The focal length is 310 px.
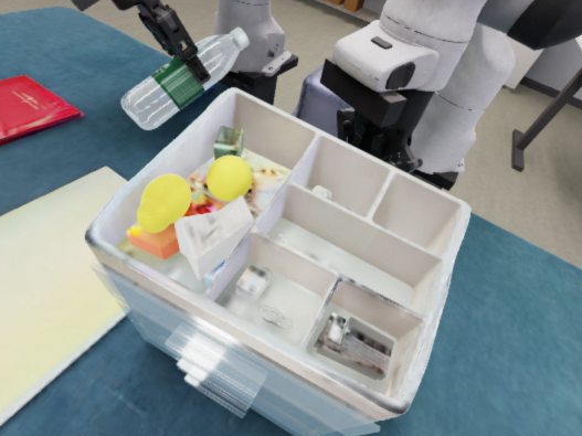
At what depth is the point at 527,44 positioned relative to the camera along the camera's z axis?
308 millimetres

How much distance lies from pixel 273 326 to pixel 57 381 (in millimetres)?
261

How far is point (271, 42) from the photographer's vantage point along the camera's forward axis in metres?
0.749

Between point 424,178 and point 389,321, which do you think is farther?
point 424,178

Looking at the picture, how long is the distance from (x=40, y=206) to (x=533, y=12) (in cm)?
60.1

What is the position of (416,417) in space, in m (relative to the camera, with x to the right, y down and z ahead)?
(0.143, 0.227, 0.346)

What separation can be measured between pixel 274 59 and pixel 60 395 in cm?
78.3

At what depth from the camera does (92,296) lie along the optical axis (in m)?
0.370

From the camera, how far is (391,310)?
0.188 m

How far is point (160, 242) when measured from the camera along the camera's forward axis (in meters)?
0.206

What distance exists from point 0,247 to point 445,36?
52.7 centimetres

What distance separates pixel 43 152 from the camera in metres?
0.502

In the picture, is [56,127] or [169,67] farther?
[56,127]

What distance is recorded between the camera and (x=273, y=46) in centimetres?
77.2

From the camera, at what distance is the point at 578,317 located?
47.9 cm

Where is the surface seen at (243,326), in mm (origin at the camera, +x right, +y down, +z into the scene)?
(-26, 61, 177)

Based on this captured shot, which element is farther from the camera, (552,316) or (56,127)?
(56,127)

